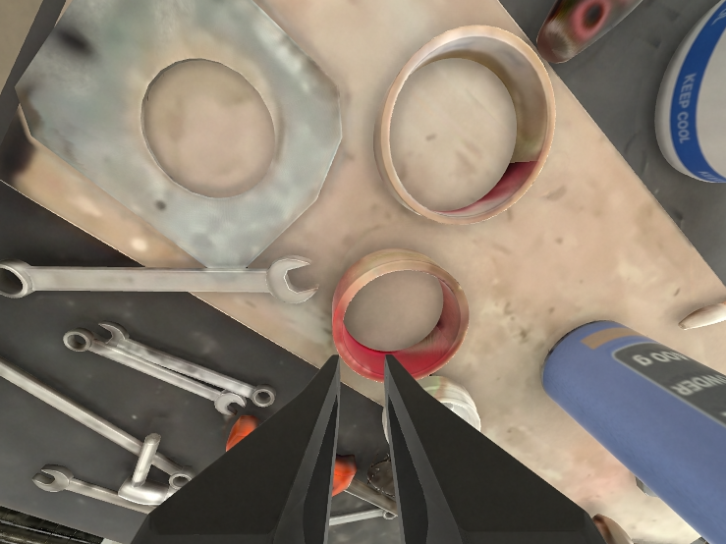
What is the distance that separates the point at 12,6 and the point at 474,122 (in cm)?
124.5

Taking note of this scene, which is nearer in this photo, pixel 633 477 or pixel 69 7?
pixel 69 7

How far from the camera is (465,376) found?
209 millimetres

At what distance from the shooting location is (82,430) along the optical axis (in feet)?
0.66

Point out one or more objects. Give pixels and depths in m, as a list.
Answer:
- tape roll (489,49): 0.128 m
- dull open-end wrench (87,489): 0.213 m
- large silver wrench (251,276): 0.156 m
- small wrench (148,366): 0.180 m
- grey metal plate (98,55): 0.122 m

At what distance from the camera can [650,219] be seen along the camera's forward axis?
0.18 meters

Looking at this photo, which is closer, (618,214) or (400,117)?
(400,117)

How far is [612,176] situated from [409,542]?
21.1 cm

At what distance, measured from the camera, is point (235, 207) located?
149mm

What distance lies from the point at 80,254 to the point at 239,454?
18.3cm

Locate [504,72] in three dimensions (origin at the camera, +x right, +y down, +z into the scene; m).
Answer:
(0.070, -0.099, 0.139)

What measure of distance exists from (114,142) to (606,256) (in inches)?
11.43

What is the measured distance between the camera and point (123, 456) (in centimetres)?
21.1

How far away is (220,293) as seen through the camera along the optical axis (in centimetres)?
16.7

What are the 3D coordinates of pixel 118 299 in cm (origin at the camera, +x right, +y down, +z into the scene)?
(-15.1, 1.6, 17.2)

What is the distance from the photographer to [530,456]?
24.5 centimetres

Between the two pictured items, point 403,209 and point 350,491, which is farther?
point 350,491

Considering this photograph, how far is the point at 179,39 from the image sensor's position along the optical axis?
123 millimetres
